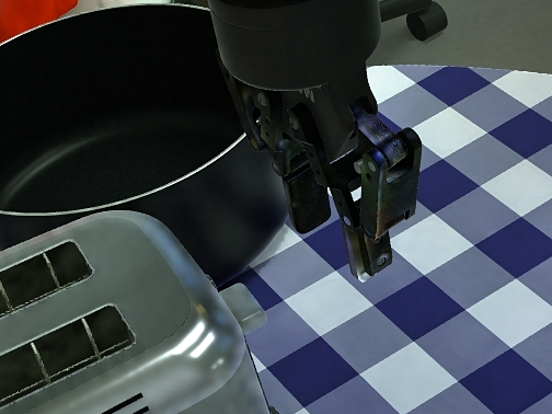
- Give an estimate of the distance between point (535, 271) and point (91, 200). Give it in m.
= 0.329
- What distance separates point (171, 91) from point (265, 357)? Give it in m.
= 0.273
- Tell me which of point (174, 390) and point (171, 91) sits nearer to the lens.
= point (174, 390)
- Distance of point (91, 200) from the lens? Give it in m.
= 1.012
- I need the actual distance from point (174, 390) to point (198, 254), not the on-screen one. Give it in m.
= 0.271
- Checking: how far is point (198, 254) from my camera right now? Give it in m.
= 0.876
